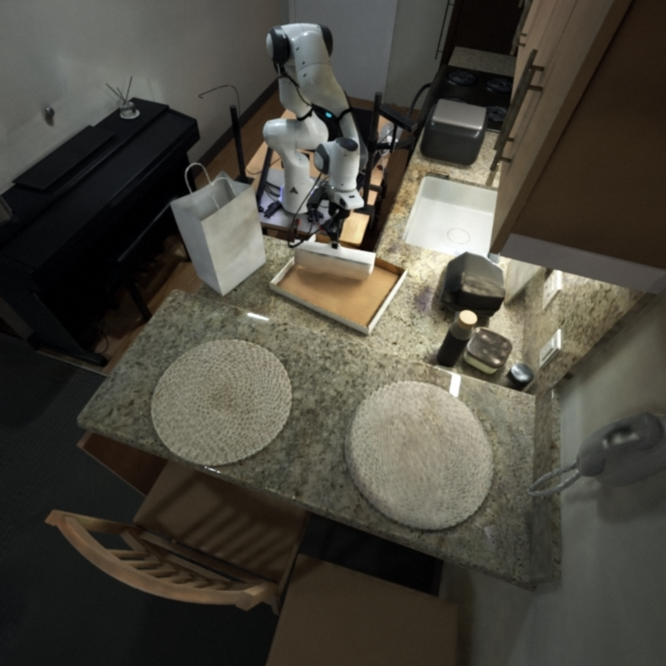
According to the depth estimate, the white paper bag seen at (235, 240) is 1.4 m from the camera.
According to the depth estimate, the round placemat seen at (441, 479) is 1.0 m from the camera.
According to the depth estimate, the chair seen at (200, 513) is 1.2 m from the camera.
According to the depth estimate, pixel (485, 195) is 2.0 m from the camera.
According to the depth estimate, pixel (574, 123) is 0.6 m from the camera.
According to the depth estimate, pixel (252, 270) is 1.5 m from the camera.
